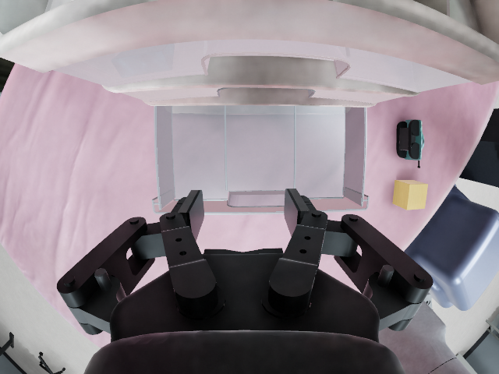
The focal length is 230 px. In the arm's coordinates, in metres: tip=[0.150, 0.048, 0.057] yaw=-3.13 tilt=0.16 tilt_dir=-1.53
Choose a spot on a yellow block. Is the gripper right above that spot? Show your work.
Yellow block: pixel (408, 201)
Going straight down, the gripper lands at: (244, 180)
Error right in the picture ≈ 0.199 m
Error up in the picture ≈ -0.023 m
Picture right, in the arm's axes = (cos(yaw), sin(yaw)) = (cos(-3.13), sin(-3.13)) = (-1.000, -0.012)
Picture up, in the arm's axes = (-sin(yaw), cos(yaw)) = (0.012, -1.000)
Move = error right * picture right + error up * picture up = 0.199 * (-1.000, -0.012) + (-0.023) * (0.012, -1.000) = (-0.199, 0.021) m
Target = tip + move = (0.150, 0.048) + (-0.199, 0.021) = (-0.049, 0.069) m
Distance to move = sqrt((-0.199)^2 + 0.021^2) = 0.200 m
Lined up (within 0.02 m)? 0.200 >= 0.02, so no
